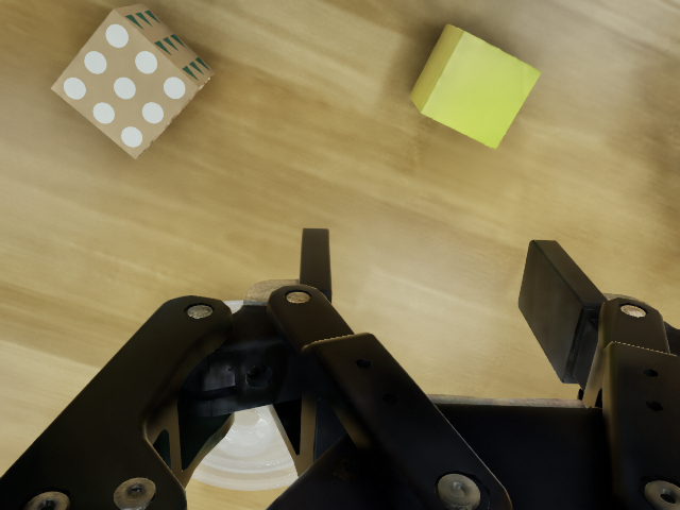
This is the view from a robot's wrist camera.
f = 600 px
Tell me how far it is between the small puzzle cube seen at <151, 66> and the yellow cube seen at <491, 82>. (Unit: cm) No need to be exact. 10 cm
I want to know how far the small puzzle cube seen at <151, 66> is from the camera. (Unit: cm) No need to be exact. 17 cm
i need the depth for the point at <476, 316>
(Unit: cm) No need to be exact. 24 cm
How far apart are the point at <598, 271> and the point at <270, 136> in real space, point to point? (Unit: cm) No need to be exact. 13 cm
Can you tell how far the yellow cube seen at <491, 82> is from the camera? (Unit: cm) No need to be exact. 18 cm
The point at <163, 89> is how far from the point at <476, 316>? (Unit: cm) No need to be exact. 14 cm
